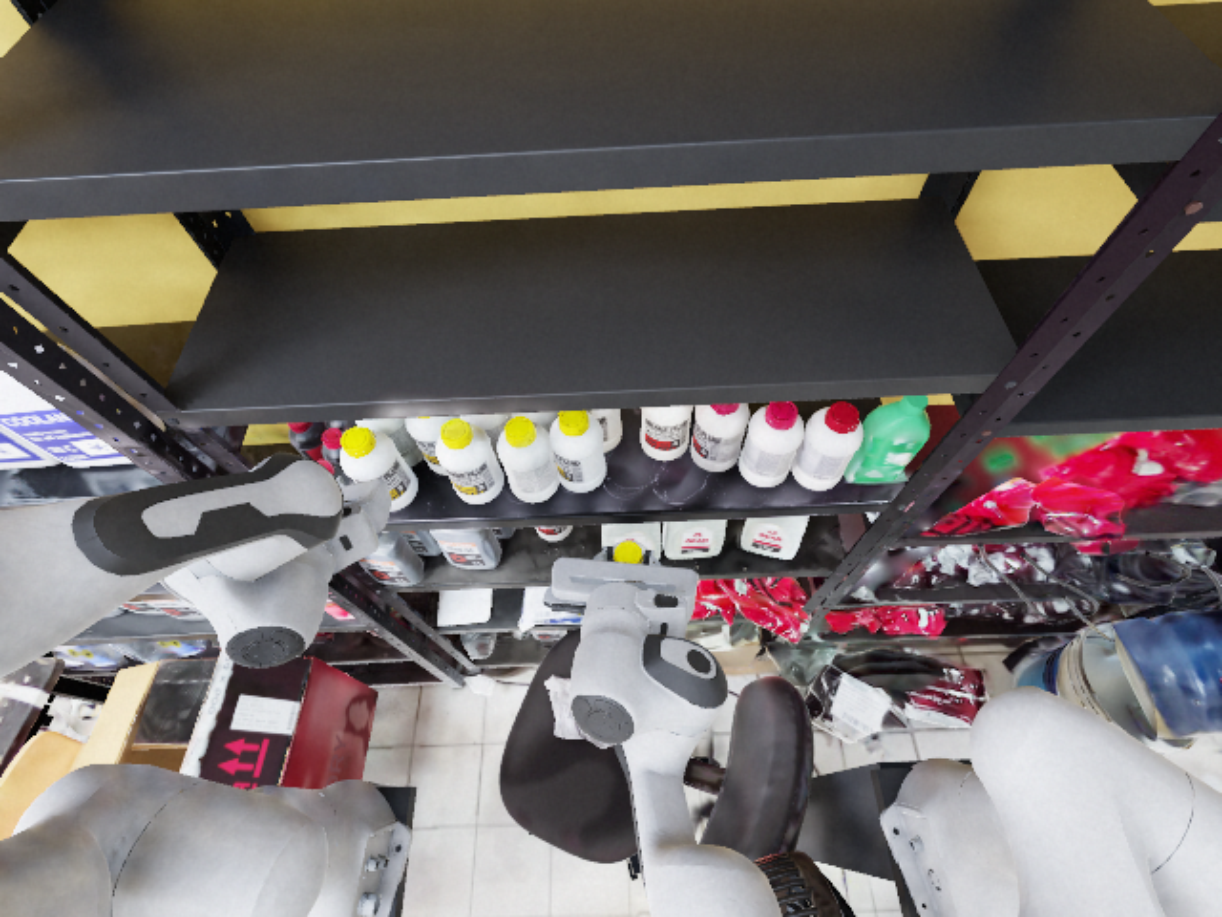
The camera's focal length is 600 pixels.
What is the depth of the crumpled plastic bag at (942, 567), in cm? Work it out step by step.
Physical size: about 16.6 cm
Opposite edges: (905, 572), (977, 563)
Size in pixels = sqrt((977 - 905)^2 + (572 - 563)^2) = 73 px
Distance = focal length * physical size / size in pixels = 600 * 16.6 / 73 = 136.4 cm
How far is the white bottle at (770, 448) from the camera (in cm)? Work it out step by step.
Physical size: about 7.3 cm
Opposite edges: (744, 440), (794, 455)
Size in pixels = sqrt((794 - 744)^2 + (455 - 440)^2) = 52 px
Distance = focal length * physical size / size in pixels = 600 * 7.3 / 52 = 84.2 cm
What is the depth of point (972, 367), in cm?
64.8
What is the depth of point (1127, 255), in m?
0.500
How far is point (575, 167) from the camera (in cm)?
42.0
